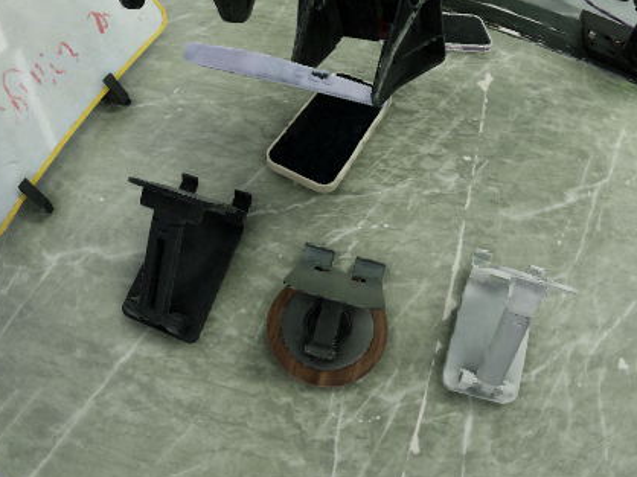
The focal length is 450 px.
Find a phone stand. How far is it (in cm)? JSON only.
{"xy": [332, 331], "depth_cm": 31.5}
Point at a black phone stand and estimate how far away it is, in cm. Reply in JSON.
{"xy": [180, 275], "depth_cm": 34.1}
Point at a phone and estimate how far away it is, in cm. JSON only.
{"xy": [323, 81], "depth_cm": 26.4}
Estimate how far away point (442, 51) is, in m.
0.339
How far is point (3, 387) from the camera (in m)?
0.260
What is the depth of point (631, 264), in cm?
40.5
